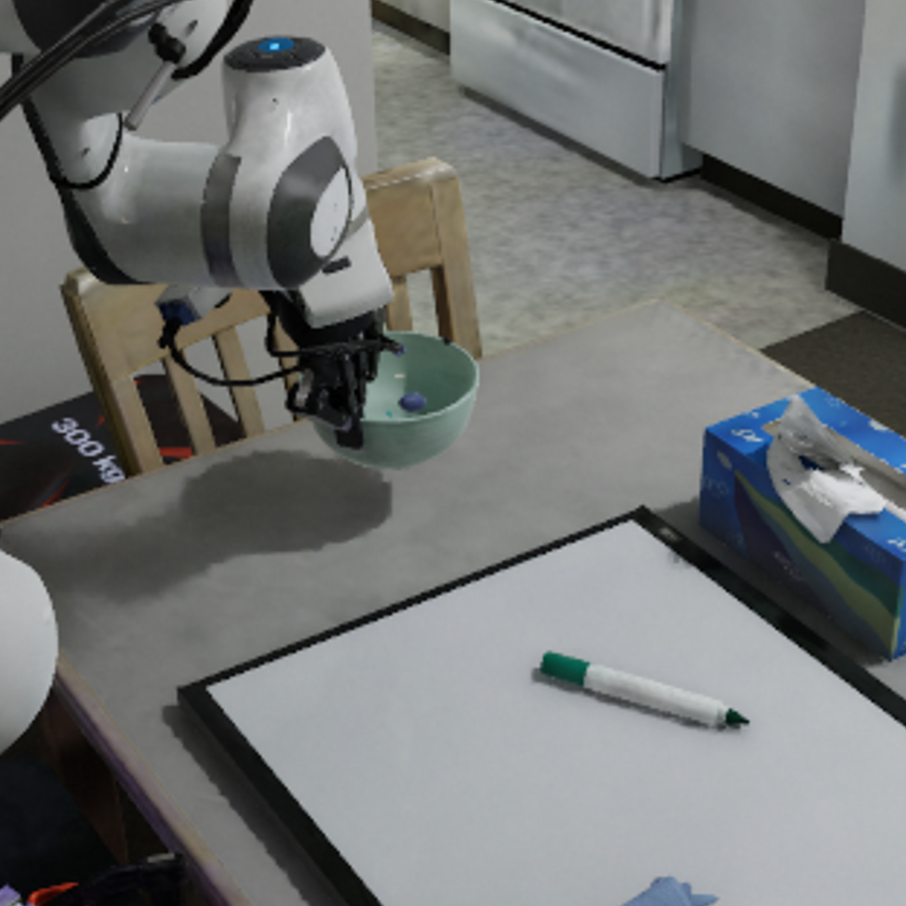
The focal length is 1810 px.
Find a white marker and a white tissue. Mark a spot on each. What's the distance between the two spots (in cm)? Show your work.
White marker: at (678, 704), depth ≈ 128.2 cm
White tissue: at (817, 492), depth ≈ 136.8 cm
Offset across the image ≈ 19.1 cm
Depth offset = 136.8 − 128.2 = 8.6 cm
Total distance = √(offset across the image² + depth offset²) = √(19.1² + 8.6²) = 20.9 cm
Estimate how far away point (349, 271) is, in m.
1.277
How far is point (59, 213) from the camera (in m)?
2.420
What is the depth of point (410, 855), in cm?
119.0
